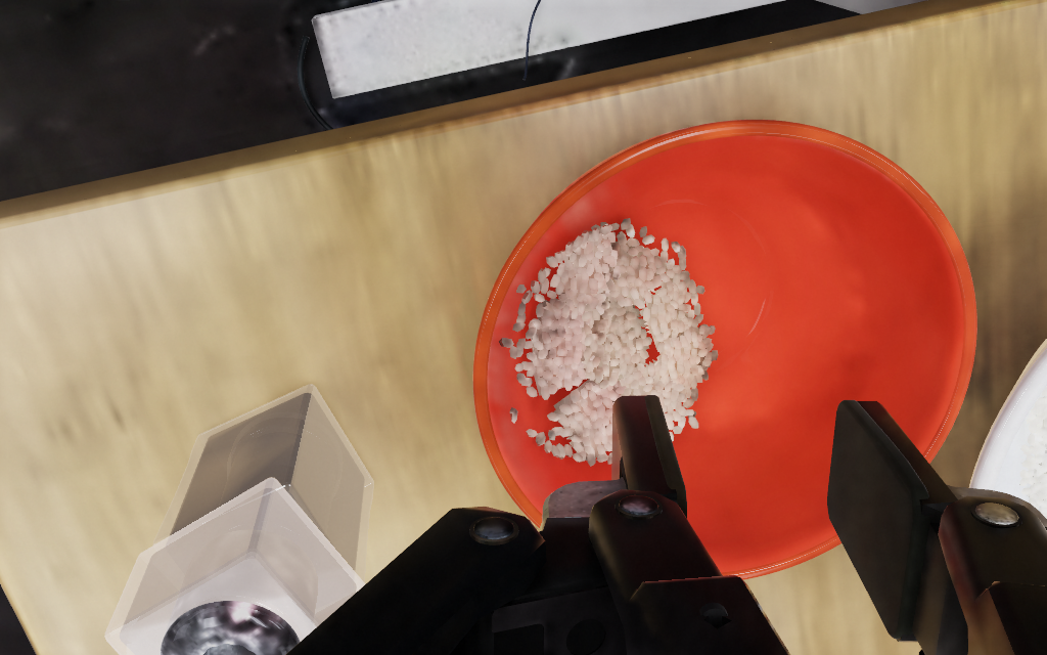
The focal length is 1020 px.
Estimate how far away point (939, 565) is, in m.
0.130
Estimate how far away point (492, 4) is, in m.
0.957
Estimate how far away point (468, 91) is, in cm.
102.2
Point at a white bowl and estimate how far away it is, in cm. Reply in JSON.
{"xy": [1005, 471], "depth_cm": 28.6}
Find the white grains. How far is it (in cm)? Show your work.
Position in the image: (590, 267)
Opposite edges: (561, 309), (596, 228)
Size in the image = √((596 − 561)² + (309 − 228)²) = 88 px
True size ≈ 2.1 cm
Depth = focal length × true size / size in the image = 1020 × 2.1 / 88 = 24.3 cm
